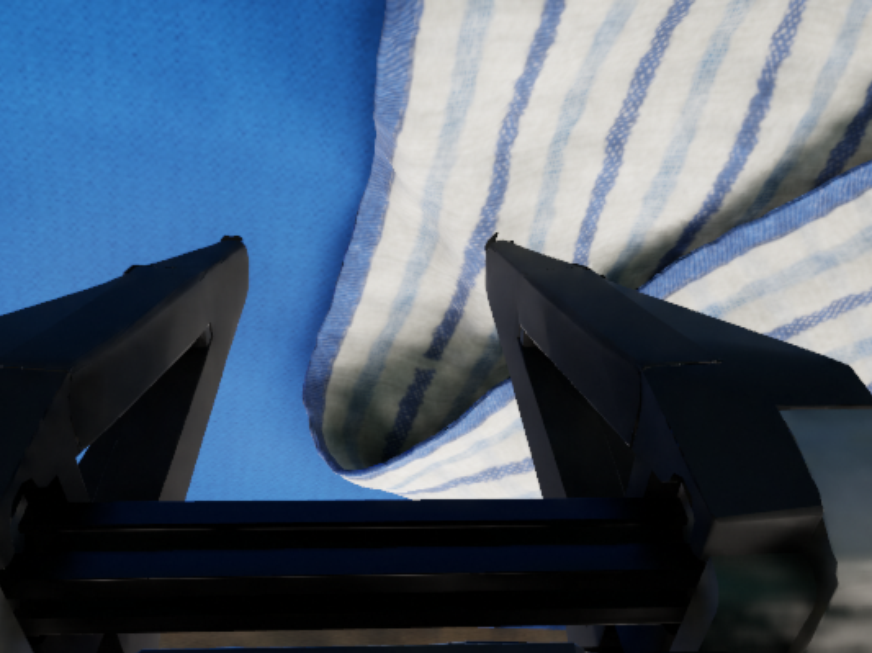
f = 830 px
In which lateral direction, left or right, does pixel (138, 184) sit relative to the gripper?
left
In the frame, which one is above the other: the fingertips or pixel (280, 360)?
the fingertips
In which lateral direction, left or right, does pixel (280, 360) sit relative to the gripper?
left
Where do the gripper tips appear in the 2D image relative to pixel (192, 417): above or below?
above
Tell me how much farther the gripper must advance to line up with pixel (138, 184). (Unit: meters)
0.028 m
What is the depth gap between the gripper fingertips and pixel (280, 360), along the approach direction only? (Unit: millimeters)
29 mm
